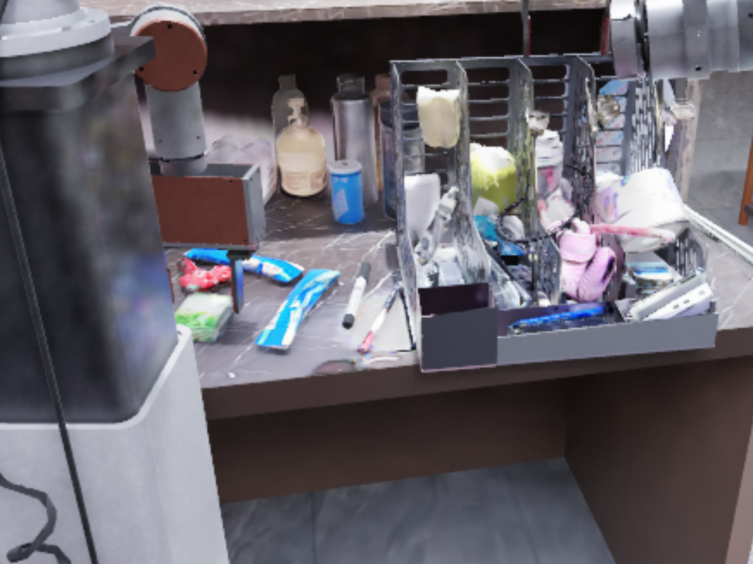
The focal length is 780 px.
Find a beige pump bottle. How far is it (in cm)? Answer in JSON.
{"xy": [297, 152], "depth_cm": 120.6}
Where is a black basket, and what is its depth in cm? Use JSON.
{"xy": [458, 268], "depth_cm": 102.6}
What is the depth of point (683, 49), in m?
0.644
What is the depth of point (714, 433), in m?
1.092
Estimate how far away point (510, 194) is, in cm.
97.9
